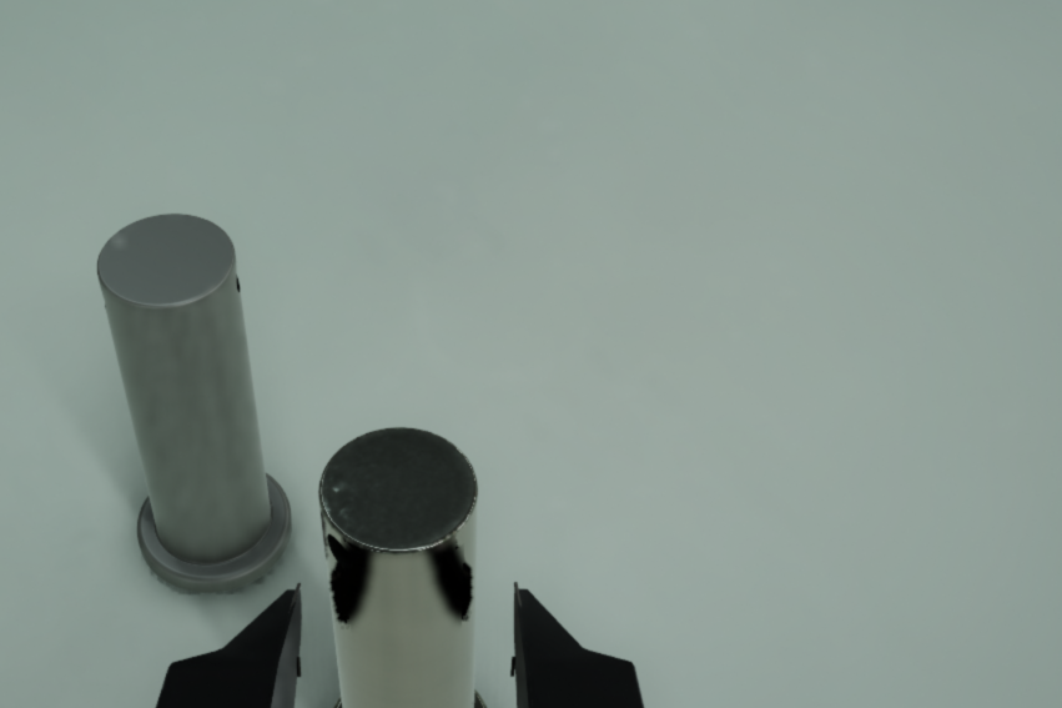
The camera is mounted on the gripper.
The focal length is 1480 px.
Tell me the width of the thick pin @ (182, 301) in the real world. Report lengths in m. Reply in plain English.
The thick pin @ (182, 301) is roughly 0.019 m across.

